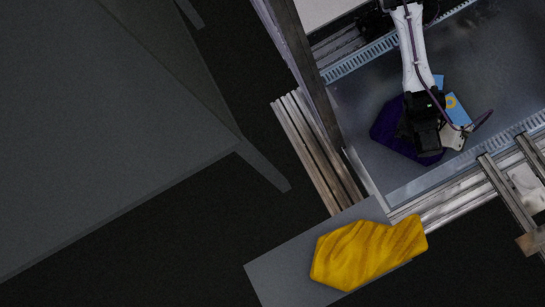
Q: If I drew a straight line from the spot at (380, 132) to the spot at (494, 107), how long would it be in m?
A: Around 0.29 m
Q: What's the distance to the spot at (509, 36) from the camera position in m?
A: Around 1.53 m
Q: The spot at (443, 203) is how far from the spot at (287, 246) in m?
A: Around 0.41 m
